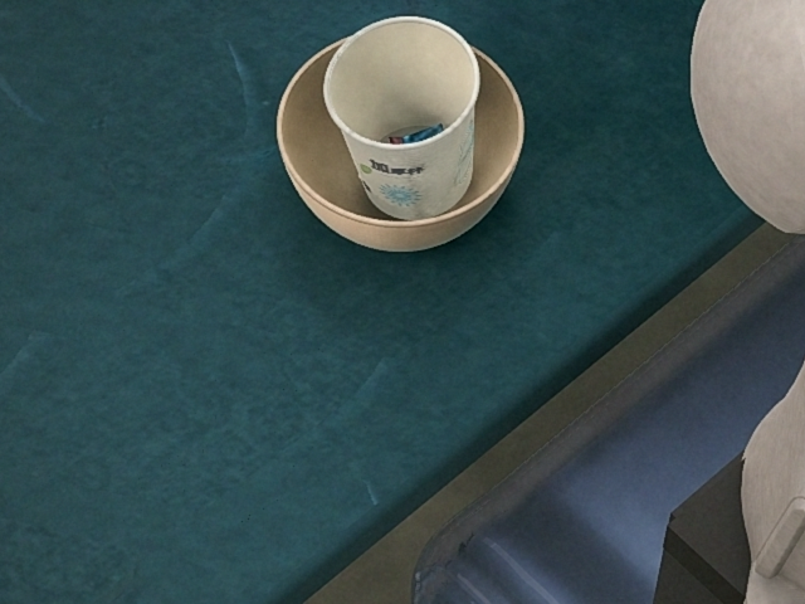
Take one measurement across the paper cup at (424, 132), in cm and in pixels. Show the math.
True size ≈ 9.6 cm
Endpoints: (373, 23), (457, 202)
Apparent size = sqrt((457 - 373)^2 + (202 - 23)^2) = 198 px
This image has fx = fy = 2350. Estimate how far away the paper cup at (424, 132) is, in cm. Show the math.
Depth = focal length * true size / apparent size = 2350 * 9.6 / 198 = 113.9 cm
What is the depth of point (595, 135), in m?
1.179
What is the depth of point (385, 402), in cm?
109.3
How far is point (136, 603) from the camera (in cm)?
103.4
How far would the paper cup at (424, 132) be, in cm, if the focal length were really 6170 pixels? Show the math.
Depth = focal length * true size / apparent size = 6170 * 9.6 / 198 = 299.2 cm
